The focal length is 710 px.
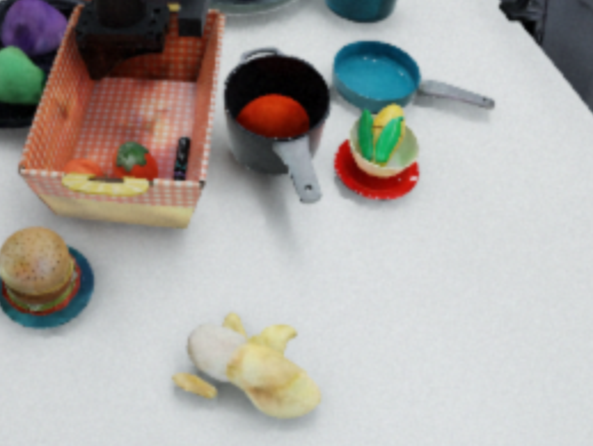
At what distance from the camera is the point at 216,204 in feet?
2.480

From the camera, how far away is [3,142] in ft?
2.535

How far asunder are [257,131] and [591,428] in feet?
1.506

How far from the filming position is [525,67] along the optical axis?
37.54 inches

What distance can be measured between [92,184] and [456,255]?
38.3cm

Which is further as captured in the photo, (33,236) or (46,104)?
(46,104)

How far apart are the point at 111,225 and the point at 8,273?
0.143m

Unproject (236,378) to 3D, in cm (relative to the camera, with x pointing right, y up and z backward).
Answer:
(-4.9, -13.2, -59.0)

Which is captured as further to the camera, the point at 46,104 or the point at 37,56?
the point at 37,56

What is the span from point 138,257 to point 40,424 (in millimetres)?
199

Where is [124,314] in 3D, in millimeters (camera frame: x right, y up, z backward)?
(-163, -90, -665)

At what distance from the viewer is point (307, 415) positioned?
0.626m

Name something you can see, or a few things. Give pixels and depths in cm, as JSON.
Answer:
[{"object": "black pot without lid", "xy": [305, 83], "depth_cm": 79.0}, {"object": "small blue frying pan", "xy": [376, 83], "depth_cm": 89.4}, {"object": "toy hamburger", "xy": [24, 259], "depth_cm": 61.0}, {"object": "teal plate", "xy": [85, 280], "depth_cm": 67.2}, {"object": "banana plush toy", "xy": [225, 348], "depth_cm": 59.7}, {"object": "green pear plush toy", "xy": [8, 69], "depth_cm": 75.2}]

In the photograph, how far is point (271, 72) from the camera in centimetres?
79.0

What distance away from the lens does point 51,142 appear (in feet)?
2.288

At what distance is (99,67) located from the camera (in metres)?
0.798

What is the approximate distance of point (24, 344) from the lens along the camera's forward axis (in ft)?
2.073

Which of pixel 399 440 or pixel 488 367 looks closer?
pixel 399 440
